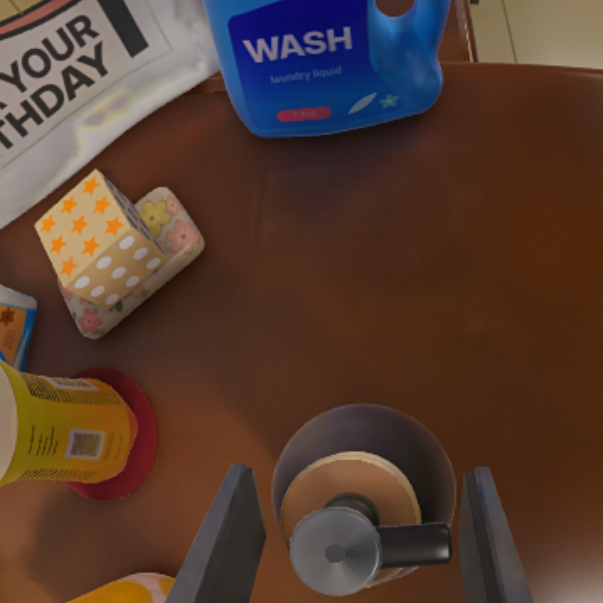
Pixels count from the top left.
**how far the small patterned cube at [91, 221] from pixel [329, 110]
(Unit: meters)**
0.168 m

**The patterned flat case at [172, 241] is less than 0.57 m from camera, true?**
Yes

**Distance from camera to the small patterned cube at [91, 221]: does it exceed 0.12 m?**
Yes

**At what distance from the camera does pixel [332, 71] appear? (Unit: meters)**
0.290 m

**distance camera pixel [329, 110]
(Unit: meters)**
0.324 m

